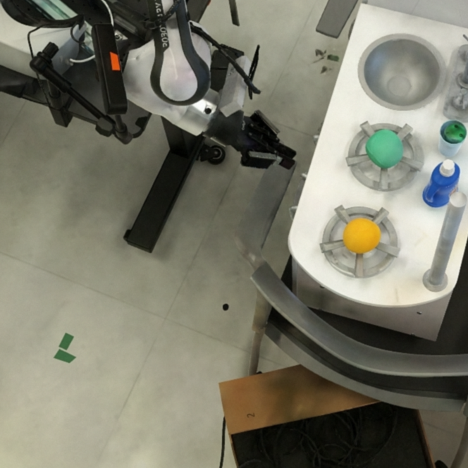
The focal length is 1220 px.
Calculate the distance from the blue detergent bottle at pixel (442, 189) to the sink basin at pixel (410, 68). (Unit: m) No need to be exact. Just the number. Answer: 0.3
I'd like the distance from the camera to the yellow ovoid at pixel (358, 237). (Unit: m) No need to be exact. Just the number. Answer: 2.1
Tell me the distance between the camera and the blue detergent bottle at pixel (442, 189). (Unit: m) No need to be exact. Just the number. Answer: 2.1
